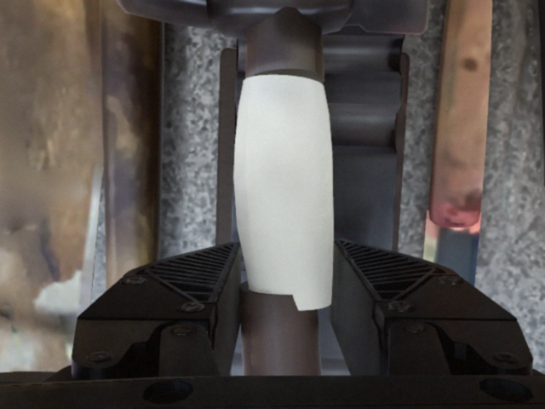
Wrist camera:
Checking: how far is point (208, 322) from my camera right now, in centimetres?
Around 9.1 centimetres.
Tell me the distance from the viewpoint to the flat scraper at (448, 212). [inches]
Around 11.1 inches.
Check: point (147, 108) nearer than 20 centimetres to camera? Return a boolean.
False
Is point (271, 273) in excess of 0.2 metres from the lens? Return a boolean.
False
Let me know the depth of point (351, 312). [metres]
Around 0.125 metres.
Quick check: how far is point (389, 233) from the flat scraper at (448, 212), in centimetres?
Around 11.6 centimetres.
